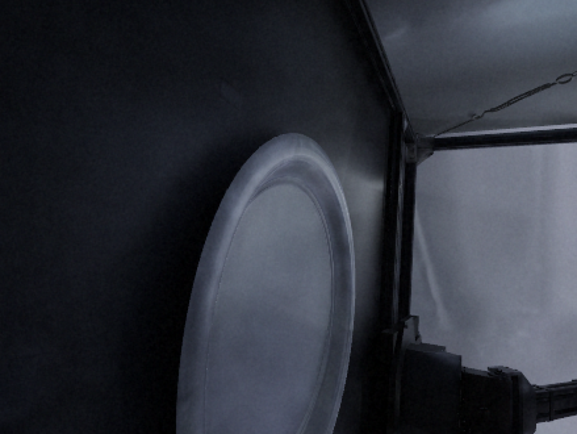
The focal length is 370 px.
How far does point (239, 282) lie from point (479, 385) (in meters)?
0.449

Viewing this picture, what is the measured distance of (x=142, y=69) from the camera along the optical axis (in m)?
0.147

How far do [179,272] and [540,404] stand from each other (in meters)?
0.597

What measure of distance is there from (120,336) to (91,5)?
123 mm

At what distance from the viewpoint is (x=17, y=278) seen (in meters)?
0.107

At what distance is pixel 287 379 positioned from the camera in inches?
10.83

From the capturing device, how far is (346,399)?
416mm

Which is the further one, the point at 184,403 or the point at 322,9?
the point at 322,9

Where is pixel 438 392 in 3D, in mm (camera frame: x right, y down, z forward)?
(192, 226, 485)

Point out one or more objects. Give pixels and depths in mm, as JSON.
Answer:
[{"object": "white plate", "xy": [235, 326], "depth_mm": 212}]

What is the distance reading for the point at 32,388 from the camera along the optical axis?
11.2cm

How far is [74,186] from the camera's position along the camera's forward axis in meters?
0.122

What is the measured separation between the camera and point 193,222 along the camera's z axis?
0.178 metres

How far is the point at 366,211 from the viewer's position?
475mm

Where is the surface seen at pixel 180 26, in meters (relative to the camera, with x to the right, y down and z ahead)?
(-0.050, -0.088, 0.166)

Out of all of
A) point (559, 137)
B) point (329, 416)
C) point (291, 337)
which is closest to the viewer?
point (291, 337)

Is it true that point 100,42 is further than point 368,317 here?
No

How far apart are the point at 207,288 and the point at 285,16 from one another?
0.678 ft
